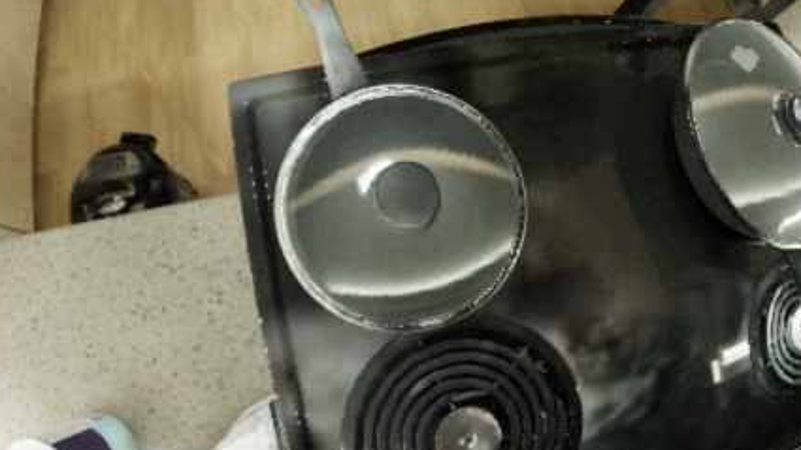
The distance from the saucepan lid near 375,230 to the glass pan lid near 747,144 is 37.9cm.
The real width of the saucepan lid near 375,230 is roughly 18.8cm.
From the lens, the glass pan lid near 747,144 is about 40.6cm away.
